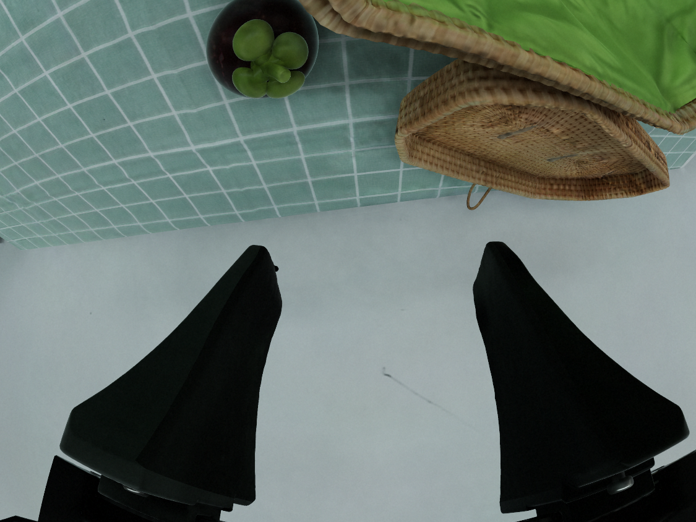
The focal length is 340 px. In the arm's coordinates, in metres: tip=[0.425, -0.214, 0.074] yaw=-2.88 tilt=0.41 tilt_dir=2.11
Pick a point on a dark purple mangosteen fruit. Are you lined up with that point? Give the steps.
Dark purple mangosteen fruit: pixel (242, 41)
Spot straight below the gripper: (340, 8)
Offset right in the picture: about -0.048 m
Offset up in the picture: about 0.018 m, ignoring height (the point only appears below the landing spot because of the viewpoint)
Picture right, in the arm's axes = (cos(yaw), sin(yaw)) = (cos(-2.88), sin(-2.88)) = (-0.966, -0.259)
Picture up, in the arm's axes = (-sin(yaw), cos(yaw)) = (0.259, -0.966)
Move = offset right * picture right + offset up * picture up = -0.048 * (-0.966, -0.259) + 0.018 * (0.259, -0.966) = (0.051, -0.005) m
New position = tip + move = (0.425, -0.214) + (0.051, -0.005) = (0.476, -0.219) m
Length of the move = sqrt(0.051^2 + (-0.005)^2) = 0.051 m
Lined up (within 0.02 m)? 0.051 >= 0.02, so no
